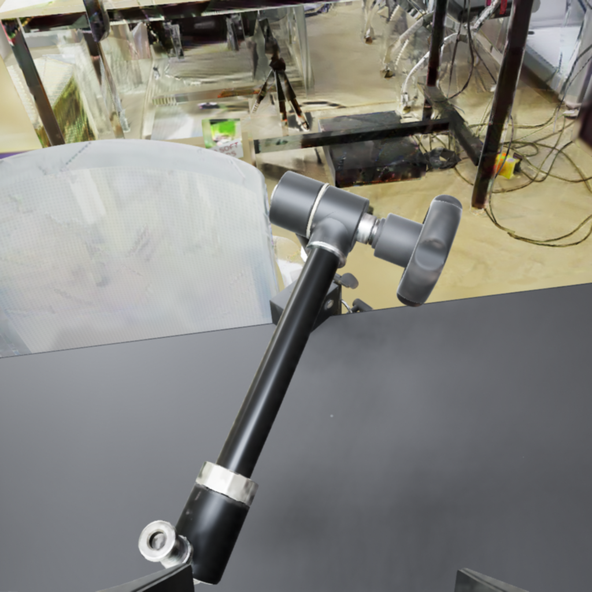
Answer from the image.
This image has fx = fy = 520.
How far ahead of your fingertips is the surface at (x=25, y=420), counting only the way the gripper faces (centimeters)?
~30.7 centimeters.
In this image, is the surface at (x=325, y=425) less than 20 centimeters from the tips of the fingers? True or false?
False.
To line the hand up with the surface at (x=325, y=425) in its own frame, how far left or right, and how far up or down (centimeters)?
Right by 0.9 centimeters / down by 16.3 centimeters.
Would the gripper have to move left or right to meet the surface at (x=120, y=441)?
Left.
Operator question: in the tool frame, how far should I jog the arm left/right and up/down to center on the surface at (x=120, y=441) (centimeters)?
Left by 18.0 centimeters / down by 17.7 centimeters.
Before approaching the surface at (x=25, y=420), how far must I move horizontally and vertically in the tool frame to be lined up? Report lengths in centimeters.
Left by 28.1 centimeters / down by 17.2 centimeters.
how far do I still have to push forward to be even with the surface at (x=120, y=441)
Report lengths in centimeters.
~28.3 centimeters.
